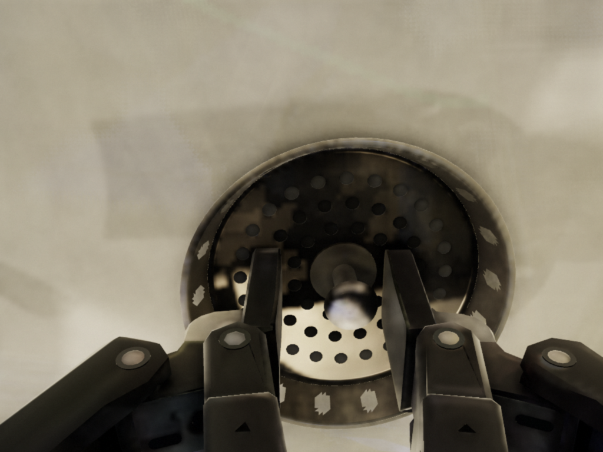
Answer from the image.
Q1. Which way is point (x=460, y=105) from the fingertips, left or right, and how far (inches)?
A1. 1.3 in right

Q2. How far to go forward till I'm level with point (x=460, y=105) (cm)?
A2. ~1.4 cm

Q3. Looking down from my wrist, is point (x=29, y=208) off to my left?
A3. yes

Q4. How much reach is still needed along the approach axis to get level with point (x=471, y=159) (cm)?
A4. ~1.5 cm

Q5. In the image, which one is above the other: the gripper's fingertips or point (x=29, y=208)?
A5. point (x=29, y=208)

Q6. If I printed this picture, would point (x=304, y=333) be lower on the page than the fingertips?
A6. yes

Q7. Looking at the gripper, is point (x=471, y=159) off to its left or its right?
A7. right

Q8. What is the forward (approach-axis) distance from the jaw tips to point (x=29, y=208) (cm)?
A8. ~1.8 cm

